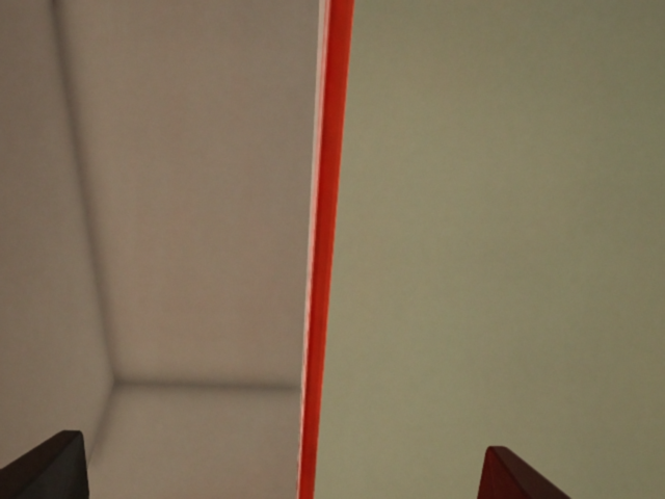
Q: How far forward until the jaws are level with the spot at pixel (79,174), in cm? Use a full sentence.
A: Ignoring sideways offset, the spot at pixel (79,174) is ahead of the fingertips along the gripper's axis by 24.8 cm.
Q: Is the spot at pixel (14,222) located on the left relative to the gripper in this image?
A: Yes.
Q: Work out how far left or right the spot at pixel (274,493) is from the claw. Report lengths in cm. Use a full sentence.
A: The side offset from the fingertips to the spot at pixel (274,493) works out to 1.8 cm left.
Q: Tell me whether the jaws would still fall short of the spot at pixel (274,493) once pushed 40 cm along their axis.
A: No.
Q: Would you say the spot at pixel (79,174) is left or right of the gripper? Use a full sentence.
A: The spot at pixel (79,174) is positioned to the gripper's left.
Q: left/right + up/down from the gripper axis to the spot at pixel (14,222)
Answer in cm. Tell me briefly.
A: Go 10.6 cm left and 3.1 cm down.
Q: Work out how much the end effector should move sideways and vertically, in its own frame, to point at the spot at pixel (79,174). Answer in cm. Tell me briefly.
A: The gripper should go 10.7 cm left and 4.2 cm down.
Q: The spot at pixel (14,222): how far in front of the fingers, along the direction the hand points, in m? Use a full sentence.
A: Ignoring sideways offset, the spot at pixel (14,222) is ahead of the fingertips along the gripper's axis by 0.165 m.
